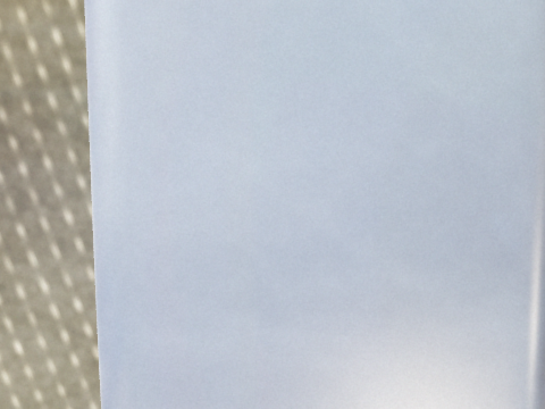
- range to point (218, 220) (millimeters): 91
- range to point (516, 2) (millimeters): 89
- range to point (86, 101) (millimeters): 797
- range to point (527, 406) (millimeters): 97
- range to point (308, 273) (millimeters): 92
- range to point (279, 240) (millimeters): 91
